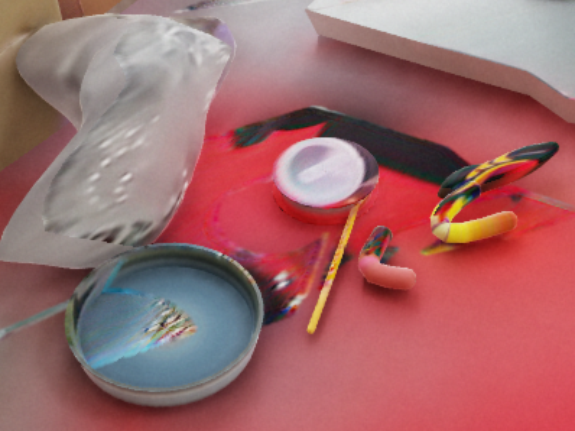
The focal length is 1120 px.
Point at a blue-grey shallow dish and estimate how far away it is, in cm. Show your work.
Pixel: (150, 314)
Opposite edges: (65, 325), (261, 325)
Span in the image = 261 − 65 = 196 px
Physical span ≈ 14.5 cm
Distance = focal length × physical span ÷ span in the image = 1120 × 14.5 ÷ 196 = 82.9 cm
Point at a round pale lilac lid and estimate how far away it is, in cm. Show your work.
Pixel: (330, 172)
Opposite edges: (273, 181), (378, 181)
Span in the image = 378 − 273 = 105 px
Physical span ≈ 8.7 cm
Distance = focal length × physical span ÷ span in the image = 1120 × 8.7 ÷ 105 = 92.8 cm
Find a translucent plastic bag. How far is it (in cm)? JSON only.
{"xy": [142, 61], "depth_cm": 89.2}
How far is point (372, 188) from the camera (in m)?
0.92
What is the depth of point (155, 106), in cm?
89.4
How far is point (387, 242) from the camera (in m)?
0.88
